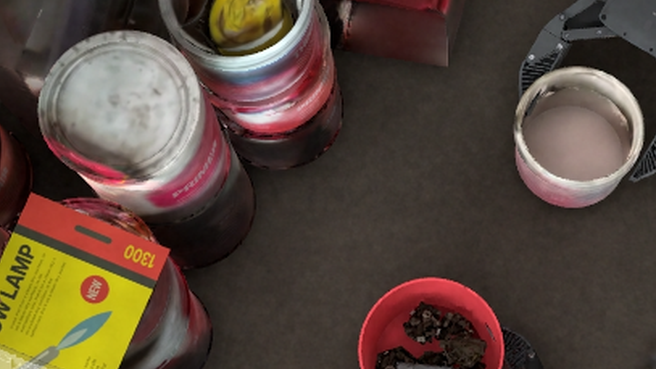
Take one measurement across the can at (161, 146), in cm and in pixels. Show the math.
Real span ≈ 14.8 cm
Edges: (66, 51), (214, 199)
Span in the image = √((214 − 66)² + (199 − 51)²) = 209 px
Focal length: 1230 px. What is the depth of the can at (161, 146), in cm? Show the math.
Distance = focal length × real span ÷ span in the image = 1230 × 14.8 ÷ 209 = 87.1 cm
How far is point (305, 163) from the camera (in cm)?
104.4
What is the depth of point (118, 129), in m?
0.81
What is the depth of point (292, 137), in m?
0.98
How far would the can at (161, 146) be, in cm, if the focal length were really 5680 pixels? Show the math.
Distance = focal length × real span ÷ span in the image = 5680 × 14.8 ÷ 209 = 402.2 cm
